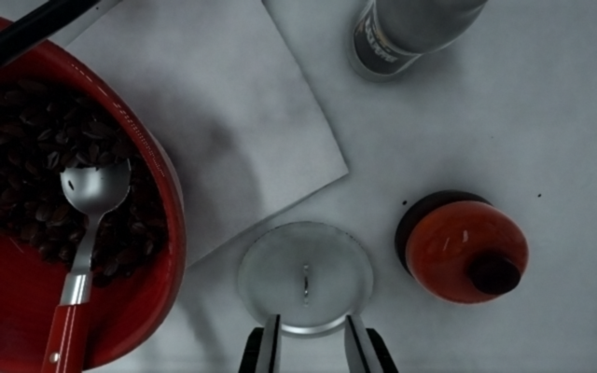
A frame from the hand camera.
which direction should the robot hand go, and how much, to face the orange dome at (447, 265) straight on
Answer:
Right 7.5 cm, then up 2.7 cm.
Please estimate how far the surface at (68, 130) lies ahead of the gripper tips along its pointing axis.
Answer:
1.6 cm.
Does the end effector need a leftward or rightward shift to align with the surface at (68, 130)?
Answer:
Left.
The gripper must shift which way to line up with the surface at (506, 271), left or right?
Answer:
Right.
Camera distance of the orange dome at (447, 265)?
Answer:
12.5 cm.
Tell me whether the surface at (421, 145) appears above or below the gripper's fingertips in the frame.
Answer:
Above.
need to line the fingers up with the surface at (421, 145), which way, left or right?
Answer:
Right.
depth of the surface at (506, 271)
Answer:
11.3 cm.
